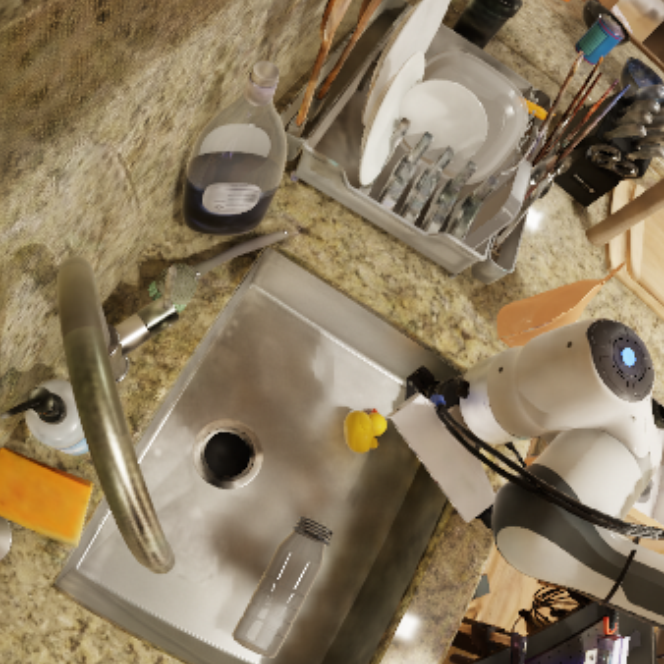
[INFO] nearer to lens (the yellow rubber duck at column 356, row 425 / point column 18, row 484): point column 18, row 484
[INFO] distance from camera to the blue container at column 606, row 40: 87.7 cm
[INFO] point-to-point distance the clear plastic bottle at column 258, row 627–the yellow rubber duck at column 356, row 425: 32.7 cm
